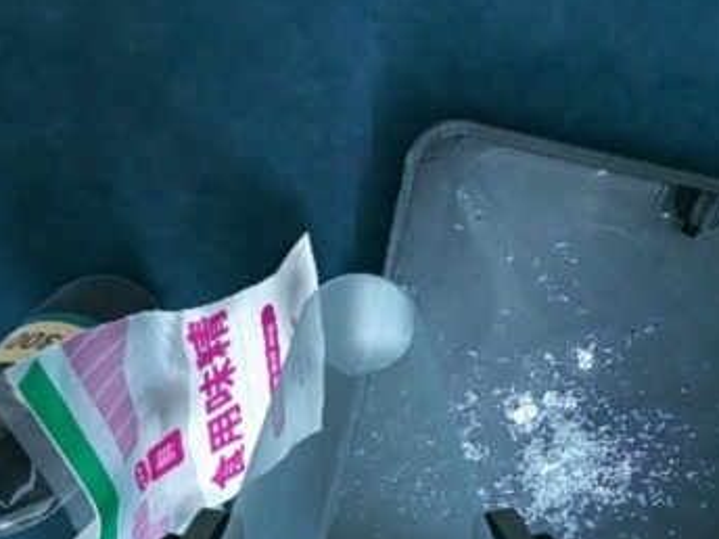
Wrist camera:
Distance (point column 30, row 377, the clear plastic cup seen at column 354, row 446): 10 centimetres
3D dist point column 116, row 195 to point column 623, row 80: 24 centimetres
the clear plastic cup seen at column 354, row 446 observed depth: 10 centimetres
